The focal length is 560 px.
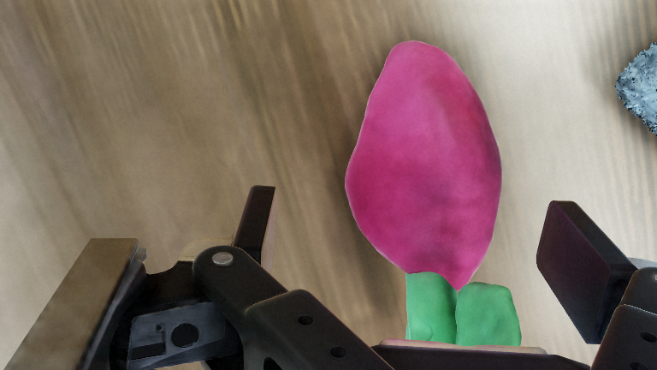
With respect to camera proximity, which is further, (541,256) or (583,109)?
(583,109)

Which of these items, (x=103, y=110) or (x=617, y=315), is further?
(x=103, y=110)

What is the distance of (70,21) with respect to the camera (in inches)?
7.54

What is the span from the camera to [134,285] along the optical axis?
0.105m

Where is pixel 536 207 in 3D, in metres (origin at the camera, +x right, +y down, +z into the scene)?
(0.078, 0.008, 0.209)

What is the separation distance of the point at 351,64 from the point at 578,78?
7.9 cm

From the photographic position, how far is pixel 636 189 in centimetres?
20.6

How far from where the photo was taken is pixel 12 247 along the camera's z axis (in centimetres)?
21.6

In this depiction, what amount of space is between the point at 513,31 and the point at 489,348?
0.127 m

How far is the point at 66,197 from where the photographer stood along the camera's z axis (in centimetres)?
21.0

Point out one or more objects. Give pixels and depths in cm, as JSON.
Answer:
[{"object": "pink plush toy", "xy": [418, 99], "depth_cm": 15.6}]

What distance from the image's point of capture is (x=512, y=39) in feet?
0.628

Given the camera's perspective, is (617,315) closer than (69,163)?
Yes

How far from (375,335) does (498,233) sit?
6.4cm

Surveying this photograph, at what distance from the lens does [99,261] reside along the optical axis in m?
0.104

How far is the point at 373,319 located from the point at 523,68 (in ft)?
0.363

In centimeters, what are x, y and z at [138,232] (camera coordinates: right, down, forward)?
(-7.3, 1.8, 21.4)

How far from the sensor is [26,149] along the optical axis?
205mm
